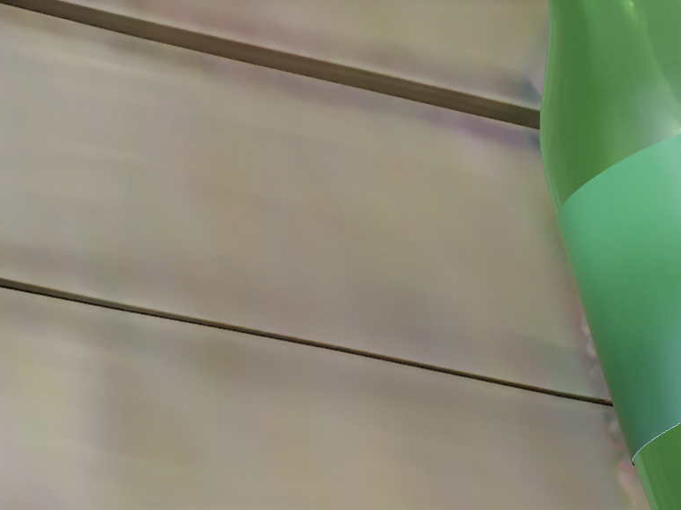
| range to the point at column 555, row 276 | 56.9 cm. |
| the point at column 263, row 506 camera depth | 53.7 cm. |
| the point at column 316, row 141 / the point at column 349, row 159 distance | 0.7 cm. |
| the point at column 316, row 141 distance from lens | 56.2 cm. |
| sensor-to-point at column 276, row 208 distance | 55.5 cm. |
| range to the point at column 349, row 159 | 56.3 cm. |
